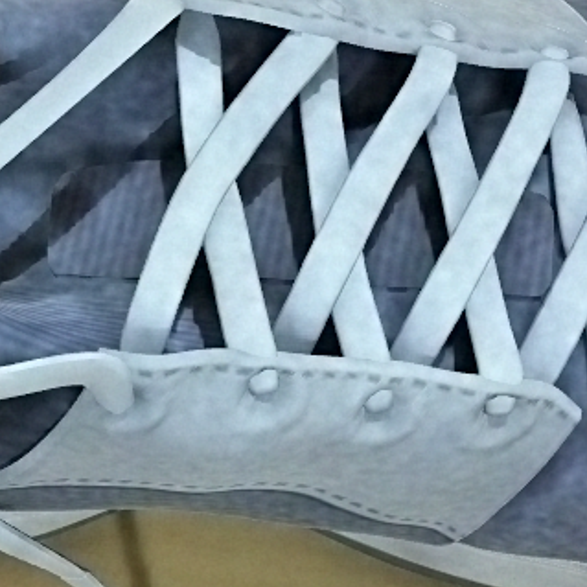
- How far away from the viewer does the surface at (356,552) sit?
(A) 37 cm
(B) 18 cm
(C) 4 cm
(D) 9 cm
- A
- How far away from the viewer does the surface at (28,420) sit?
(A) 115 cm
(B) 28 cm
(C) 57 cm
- B
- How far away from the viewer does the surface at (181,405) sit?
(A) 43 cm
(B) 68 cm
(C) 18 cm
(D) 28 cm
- D
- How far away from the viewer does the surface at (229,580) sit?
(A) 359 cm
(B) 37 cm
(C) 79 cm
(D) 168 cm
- B
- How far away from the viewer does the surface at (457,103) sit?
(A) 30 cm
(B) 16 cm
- A
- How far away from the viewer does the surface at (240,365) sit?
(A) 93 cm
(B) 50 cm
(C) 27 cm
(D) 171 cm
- C
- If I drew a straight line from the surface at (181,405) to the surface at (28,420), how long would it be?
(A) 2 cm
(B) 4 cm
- A
